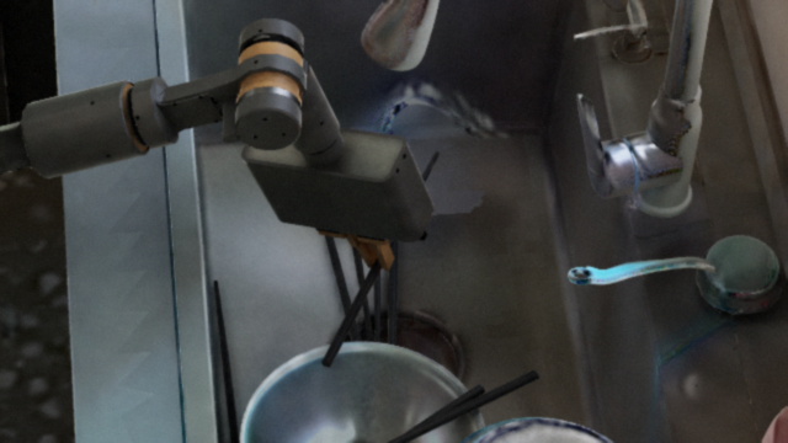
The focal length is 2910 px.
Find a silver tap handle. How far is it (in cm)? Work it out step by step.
Position in the image: (617, 179)
Edges: (585, 148), (622, 140)
Size in pixels = √((622 − 585)² + (148 − 140)²) = 38 px
Physical size ≈ 3.2 cm
Distance from the camera = focal length × physical size / size in pixels = 2910 × 3.2 / 38 = 245.1 cm
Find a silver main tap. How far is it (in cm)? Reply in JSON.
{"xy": [680, 111], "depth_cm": 235.5}
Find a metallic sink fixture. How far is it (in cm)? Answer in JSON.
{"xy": [632, 44], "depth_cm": 254.8}
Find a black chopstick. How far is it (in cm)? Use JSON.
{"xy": [349, 319], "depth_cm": 247.7}
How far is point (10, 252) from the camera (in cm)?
340.3
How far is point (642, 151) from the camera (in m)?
2.385
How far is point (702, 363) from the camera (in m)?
2.349
